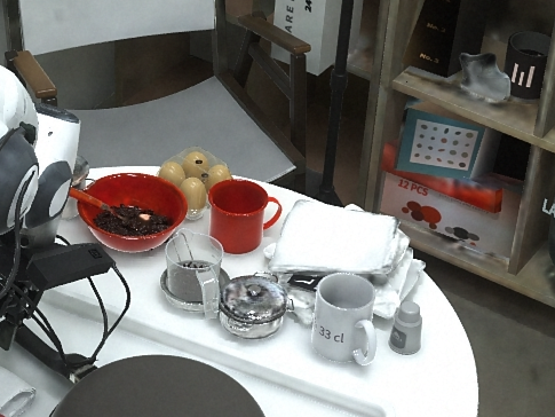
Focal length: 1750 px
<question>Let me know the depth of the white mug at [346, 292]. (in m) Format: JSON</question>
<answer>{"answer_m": 2.47}</answer>
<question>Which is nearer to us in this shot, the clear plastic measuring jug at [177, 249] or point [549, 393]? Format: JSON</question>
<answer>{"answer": "clear plastic measuring jug at [177, 249]"}</answer>
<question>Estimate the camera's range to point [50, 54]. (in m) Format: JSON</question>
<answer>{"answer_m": 3.78}</answer>
